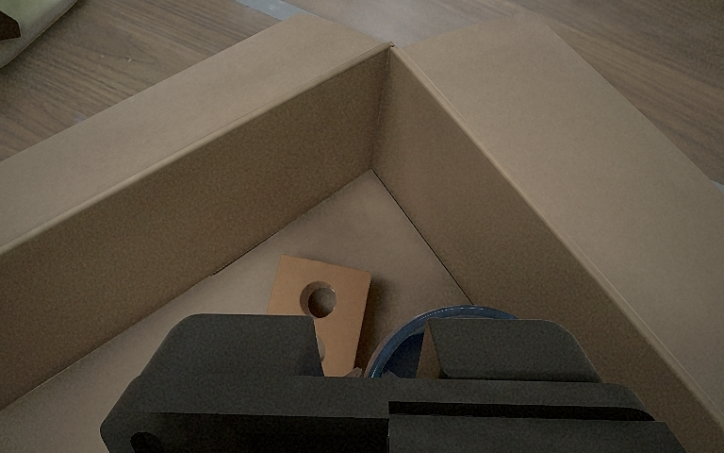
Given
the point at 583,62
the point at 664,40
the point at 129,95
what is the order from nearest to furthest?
1. the point at 583,62
2. the point at 129,95
3. the point at 664,40

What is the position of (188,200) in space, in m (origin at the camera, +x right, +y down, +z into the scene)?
(-0.075, -0.011, 0.160)

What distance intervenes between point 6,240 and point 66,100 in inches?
8.52

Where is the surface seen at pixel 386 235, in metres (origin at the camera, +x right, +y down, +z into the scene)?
(0.017, 0.006, 0.259)

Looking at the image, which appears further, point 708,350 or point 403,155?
point 403,155

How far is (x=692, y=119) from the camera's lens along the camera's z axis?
29.8 centimetres

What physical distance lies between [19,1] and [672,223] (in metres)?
0.445

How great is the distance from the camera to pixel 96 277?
168 mm

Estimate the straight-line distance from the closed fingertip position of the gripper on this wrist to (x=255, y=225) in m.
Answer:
0.115

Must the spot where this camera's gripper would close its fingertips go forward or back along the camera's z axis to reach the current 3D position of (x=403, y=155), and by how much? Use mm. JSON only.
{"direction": "forward", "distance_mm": 49}

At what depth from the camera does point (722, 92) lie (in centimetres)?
30.5

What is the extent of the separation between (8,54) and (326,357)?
33.4cm

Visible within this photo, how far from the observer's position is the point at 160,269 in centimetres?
19.9

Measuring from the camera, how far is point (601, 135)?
0.164 meters

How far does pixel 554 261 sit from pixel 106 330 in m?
0.244

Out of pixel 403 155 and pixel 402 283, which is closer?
pixel 403 155

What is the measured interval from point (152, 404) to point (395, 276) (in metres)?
0.217

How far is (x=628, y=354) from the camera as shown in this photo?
0.136 metres

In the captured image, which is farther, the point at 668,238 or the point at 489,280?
the point at 489,280

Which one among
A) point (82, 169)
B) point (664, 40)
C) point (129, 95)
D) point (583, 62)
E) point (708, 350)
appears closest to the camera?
point (708, 350)

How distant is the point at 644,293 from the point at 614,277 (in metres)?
0.012

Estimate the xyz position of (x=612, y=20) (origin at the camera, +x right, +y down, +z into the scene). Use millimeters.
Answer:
(215, -177, 320)

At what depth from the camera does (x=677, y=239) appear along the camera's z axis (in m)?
0.147

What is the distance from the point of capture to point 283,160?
0.590ft

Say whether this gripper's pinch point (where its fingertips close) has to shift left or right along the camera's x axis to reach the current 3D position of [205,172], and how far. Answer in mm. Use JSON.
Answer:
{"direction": "left", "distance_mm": 67}

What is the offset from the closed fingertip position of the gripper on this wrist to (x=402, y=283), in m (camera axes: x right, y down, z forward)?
(0.024, -0.025, 0.094)

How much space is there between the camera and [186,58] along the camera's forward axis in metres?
0.298
